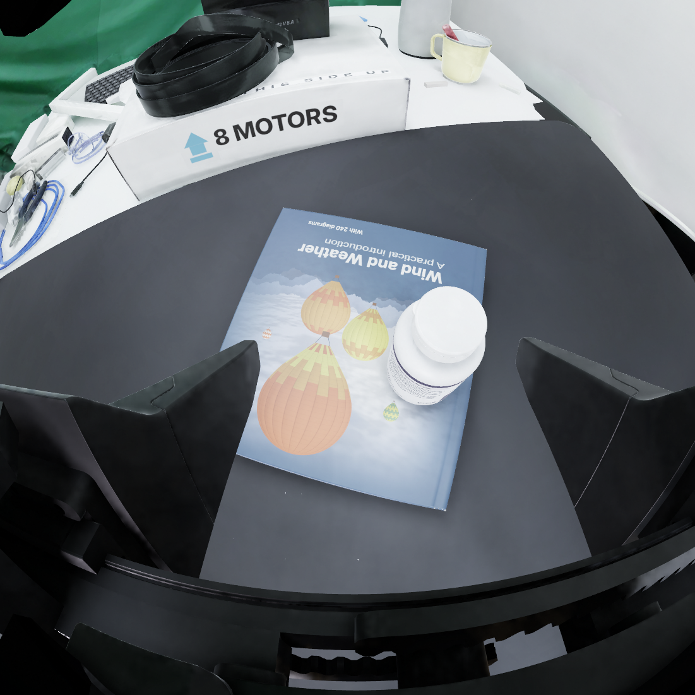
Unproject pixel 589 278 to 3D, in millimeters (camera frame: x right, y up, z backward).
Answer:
(289, 79, -343)

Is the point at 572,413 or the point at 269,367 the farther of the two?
the point at 269,367

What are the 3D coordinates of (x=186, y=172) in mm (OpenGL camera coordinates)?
(-235, 249, -427)

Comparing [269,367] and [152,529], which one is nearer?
[152,529]

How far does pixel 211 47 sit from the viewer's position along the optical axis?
380 mm

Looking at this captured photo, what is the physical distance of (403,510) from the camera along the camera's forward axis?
0.905 ft

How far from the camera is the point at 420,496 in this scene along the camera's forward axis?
9.38 inches

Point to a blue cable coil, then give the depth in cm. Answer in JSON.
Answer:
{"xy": [35, 237], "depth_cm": 43.1}

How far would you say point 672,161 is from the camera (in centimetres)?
68.1

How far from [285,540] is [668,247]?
628 millimetres

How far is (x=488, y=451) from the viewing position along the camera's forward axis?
0.29 metres

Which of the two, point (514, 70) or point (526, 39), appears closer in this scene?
point (526, 39)

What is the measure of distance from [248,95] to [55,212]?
42.9 cm

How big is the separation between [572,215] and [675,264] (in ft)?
0.65

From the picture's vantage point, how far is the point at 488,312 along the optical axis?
0.33 m

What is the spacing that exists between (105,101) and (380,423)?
0.90 meters

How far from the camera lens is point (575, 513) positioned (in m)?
0.26

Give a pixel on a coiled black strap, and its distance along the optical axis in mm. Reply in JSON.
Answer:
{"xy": [219, 74], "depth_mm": 310}

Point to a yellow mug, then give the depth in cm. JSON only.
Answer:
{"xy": [474, 46], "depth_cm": 43.7}

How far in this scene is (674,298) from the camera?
0.33 metres
